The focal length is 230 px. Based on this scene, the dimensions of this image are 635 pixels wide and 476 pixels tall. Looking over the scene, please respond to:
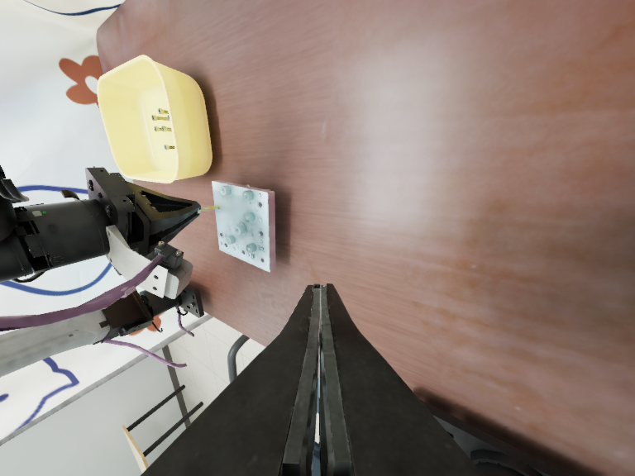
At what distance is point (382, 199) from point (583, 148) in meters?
0.139

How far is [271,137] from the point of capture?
11.49 inches

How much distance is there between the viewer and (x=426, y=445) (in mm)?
33

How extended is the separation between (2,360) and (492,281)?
0.590 m

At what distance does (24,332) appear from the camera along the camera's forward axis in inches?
12.94

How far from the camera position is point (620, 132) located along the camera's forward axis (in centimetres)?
14.1

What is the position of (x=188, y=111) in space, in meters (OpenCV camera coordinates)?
(-0.176, -0.173, 0.311)

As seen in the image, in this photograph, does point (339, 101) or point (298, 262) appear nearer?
point (339, 101)

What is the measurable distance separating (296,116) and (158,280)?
0.228 metres

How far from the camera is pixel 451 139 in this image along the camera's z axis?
189 millimetres

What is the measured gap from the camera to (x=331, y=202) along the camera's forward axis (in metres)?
0.269

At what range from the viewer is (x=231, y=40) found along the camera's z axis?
0.934 feet

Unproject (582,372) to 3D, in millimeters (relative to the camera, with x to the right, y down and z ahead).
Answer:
(213, 108, 184)

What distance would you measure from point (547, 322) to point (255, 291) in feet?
1.225

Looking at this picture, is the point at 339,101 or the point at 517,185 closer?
the point at 517,185

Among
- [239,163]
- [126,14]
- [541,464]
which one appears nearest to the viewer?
[541,464]

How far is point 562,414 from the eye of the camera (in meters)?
0.200

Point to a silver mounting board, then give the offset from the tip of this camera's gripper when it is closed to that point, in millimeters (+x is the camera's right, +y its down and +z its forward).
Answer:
(233, 211), offset (-119, -62, 223)
